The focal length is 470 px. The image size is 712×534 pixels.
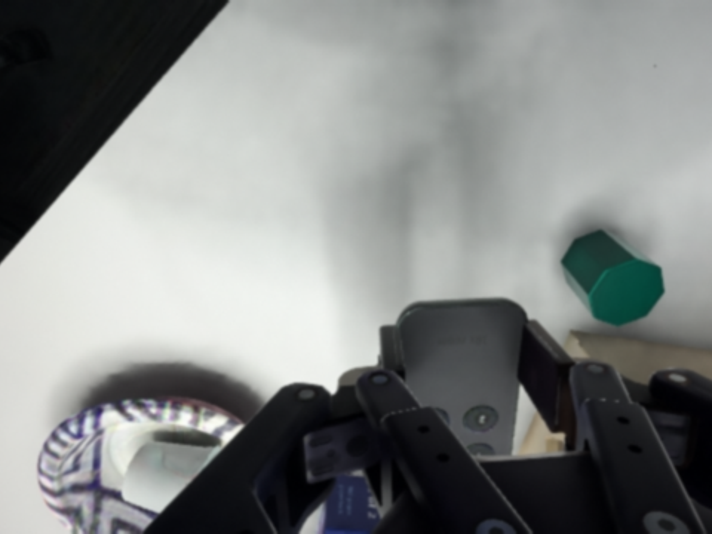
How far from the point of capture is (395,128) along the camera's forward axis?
0.777ft

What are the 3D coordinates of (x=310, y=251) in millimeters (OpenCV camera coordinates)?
(-25, -9, 269)

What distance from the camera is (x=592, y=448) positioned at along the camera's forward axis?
88 mm

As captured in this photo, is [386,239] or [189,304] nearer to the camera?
[386,239]

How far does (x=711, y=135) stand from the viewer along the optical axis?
233 mm

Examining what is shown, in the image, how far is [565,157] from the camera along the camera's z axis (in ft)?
0.789

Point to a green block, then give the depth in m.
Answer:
(619, 269), 0.225 m

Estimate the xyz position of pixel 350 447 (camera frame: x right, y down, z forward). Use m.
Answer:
(-0.001, 0.044, 0.116)

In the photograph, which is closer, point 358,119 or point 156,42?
point 358,119

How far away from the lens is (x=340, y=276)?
0.903 feet

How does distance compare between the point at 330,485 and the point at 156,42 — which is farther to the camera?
the point at 156,42

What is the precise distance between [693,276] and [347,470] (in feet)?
0.851

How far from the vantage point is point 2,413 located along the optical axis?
32.6 cm

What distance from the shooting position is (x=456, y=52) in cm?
22.0

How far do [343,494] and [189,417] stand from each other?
12.6 centimetres

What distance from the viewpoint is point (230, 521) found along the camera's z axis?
7.8 cm

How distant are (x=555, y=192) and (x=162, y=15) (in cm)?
92.6

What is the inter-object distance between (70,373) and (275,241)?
0.533ft
